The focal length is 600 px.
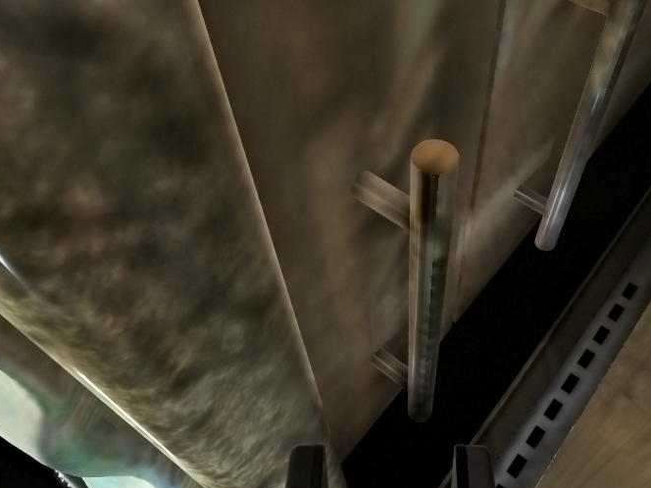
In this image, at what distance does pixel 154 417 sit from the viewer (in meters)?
0.11

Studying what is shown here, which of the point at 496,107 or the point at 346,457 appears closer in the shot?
the point at 496,107

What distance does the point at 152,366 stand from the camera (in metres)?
0.09

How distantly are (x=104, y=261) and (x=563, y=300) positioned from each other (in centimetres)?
37.4

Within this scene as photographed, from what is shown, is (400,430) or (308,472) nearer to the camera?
(308,472)

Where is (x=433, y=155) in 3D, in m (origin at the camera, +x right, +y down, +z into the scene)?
(0.027, -0.022, 0.144)

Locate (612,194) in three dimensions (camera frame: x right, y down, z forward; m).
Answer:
(0.222, -0.038, 0.440)

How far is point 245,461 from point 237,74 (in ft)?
0.29

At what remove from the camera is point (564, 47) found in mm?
259

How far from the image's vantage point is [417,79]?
0.17 m

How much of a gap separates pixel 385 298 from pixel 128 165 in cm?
19.2

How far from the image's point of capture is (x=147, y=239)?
7.8cm

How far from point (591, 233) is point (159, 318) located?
1.312 feet

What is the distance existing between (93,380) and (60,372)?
0.070 ft

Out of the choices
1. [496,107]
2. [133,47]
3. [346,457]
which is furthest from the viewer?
[346,457]

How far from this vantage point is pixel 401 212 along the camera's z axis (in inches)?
6.61

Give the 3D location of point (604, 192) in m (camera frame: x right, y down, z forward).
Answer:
(0.217, -0.040, 0.442)

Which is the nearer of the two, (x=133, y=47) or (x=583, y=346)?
(x=133, y=47)

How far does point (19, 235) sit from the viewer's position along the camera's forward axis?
6.4 cm

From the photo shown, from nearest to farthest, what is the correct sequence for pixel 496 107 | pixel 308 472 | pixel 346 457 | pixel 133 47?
pixel 133 47
pixel 308 472
pixel 496 107
pixel 346 457

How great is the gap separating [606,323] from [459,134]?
232mm

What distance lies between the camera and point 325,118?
0.483 ft

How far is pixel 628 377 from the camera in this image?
1535mm
